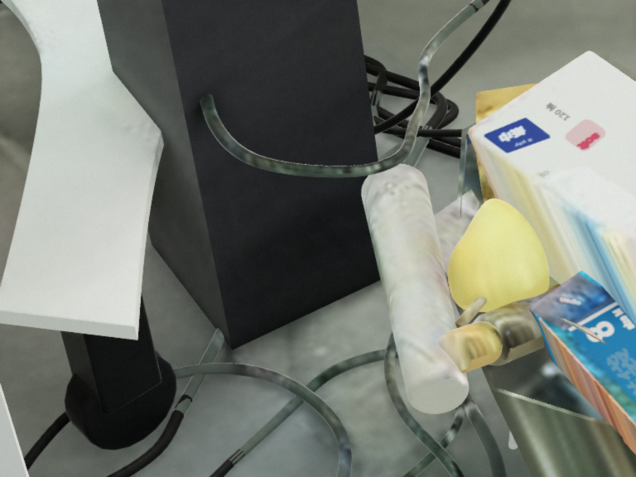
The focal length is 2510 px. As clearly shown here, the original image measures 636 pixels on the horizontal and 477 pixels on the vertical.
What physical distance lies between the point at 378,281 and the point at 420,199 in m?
0.264

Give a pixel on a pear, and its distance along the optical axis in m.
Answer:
(493, 235), 1.608 m

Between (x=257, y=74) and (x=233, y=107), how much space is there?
0.094 feet

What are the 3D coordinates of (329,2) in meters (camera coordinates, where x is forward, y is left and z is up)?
(1.726, -0.008, 0.163)

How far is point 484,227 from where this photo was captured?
1.615 m

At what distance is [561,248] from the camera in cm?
161.9

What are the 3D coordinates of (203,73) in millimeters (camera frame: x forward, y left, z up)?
(1707, 78, 112)

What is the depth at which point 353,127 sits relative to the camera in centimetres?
180.8

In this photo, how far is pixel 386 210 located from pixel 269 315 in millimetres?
253

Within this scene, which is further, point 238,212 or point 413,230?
point 238,212

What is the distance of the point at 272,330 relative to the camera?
189.0 cm

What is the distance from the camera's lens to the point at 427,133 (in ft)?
6.576

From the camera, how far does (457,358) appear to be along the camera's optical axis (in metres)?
1.555

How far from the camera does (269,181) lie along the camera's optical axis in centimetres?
179.8

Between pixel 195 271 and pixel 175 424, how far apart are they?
4.92 inches

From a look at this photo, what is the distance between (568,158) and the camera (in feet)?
5.269

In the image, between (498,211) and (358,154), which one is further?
(358,154)
